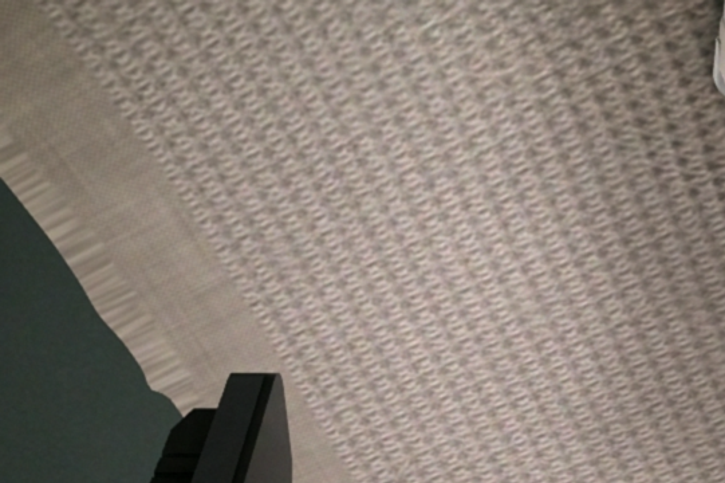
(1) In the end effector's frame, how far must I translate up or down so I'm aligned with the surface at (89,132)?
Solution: 3.8 inches down.
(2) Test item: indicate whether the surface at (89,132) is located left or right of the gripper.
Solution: Left.
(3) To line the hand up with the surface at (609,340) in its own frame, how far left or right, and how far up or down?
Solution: 1.4 inches to the right, 7.8 inches down.
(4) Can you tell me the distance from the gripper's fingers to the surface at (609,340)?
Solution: 15.3 inches.
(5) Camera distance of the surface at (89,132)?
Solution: 20.5 inches.
